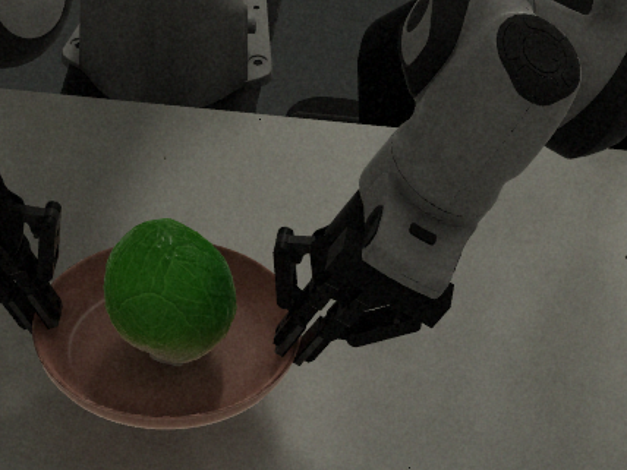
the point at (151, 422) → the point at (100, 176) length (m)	0.38
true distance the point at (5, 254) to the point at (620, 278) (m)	0.52
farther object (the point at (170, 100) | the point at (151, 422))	point at (170, 100)
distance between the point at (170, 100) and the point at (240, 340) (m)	0.49
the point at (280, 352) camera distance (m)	2.96
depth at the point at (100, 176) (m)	3.23
